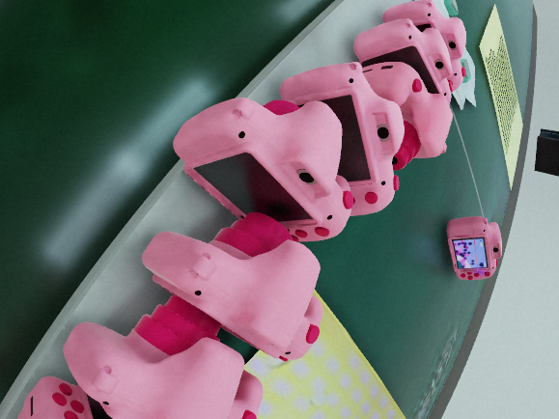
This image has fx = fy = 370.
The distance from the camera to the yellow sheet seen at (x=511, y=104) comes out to 0.555 meters.
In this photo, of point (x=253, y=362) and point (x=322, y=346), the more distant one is point (x=322, y=346).
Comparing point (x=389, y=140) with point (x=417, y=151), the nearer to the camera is point (x=389, y=140).
